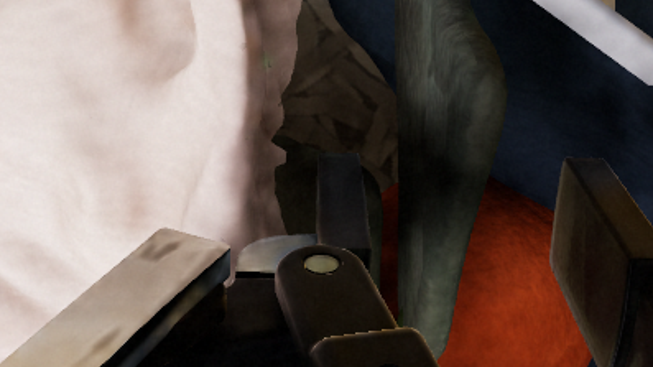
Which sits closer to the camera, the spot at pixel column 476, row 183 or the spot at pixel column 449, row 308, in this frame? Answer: The spot at pixel column 476, row 183.
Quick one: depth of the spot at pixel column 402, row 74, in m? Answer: ~0.194 meters.
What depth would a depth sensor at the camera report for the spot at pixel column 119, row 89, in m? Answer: ~0.177 meters.
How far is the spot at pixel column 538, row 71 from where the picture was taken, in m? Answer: ~0.192 meters.
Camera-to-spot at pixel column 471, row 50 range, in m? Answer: ~0.151 meters.
